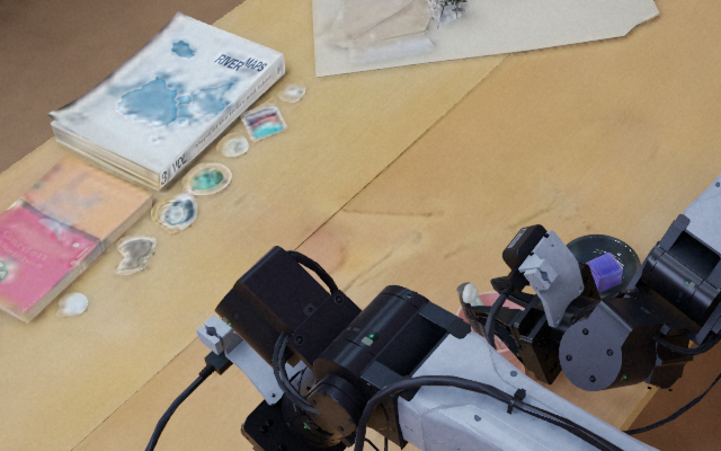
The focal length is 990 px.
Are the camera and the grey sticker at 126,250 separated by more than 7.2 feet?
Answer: no
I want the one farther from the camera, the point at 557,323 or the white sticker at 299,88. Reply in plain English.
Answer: The white sticker at 299,88, it's more distant.
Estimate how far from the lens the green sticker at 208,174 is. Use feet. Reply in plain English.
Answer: Depth: 4.3 feet.
